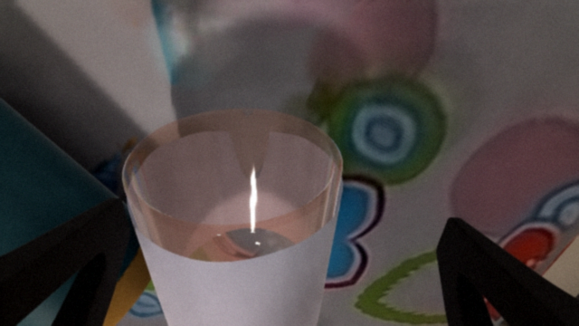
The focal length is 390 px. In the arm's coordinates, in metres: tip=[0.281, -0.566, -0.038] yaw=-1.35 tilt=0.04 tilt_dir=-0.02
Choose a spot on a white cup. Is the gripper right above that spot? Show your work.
White cup: at (274, 197)
Going straight down, the gripper lands at: (288, 133)
Offset right in the picture ≈ -0.004 m
Offset up in the picture ≈ -0.033 m
Picture right, in the arm's axes = (cos(yaw), sin(yaw)) = (cos(-1.35), sin(-1.35)) = (0.219, -0.976)
Picture up, in the arm's axes = (-sin(yaw), cos(yaw)) = (0.976, 0.219)
Move = offset right * picture right + offset up * picture up = -0.004 * (0.219, -0.976) + (-0.033) * (0.976, 0.219) = (-0.033, -0.003) m
Target = tip + move = (0.281, -0.566) + (-0.033, -0.003) = (0.248, -0.569) m
Length of the move = sqrt((-0.033)^2 + (-0.003)^2) = 0.033 m
Lined up (within 0.02 m)? 0.033 >= 0.02, so no
